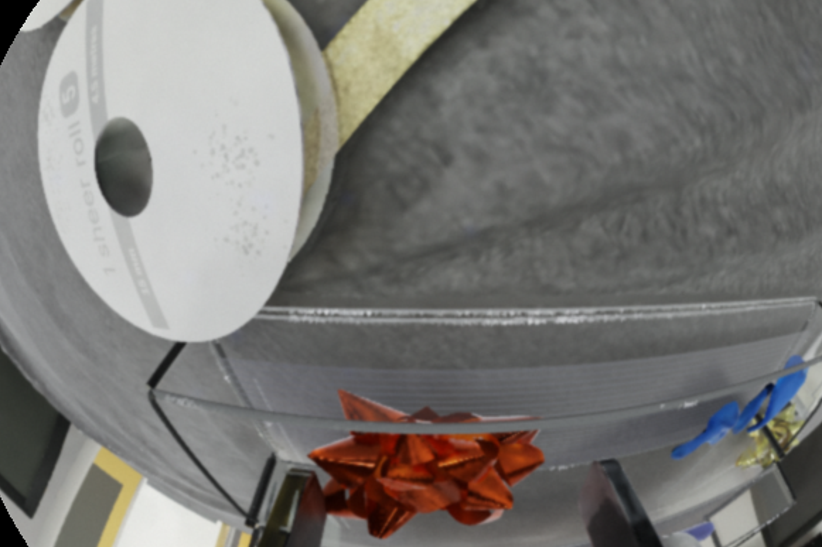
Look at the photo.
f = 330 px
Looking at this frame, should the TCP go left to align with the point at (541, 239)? no
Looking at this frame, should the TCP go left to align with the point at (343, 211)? yes
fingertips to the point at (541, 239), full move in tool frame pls 17 mm to the right, then 66 mm up, then 7 mm forward.
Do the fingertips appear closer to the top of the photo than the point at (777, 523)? Yes.
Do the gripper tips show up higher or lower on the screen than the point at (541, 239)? Lower.
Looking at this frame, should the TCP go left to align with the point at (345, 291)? yes
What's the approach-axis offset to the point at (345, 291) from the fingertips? Roughly 12 mm.
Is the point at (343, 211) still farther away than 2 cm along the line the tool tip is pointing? no
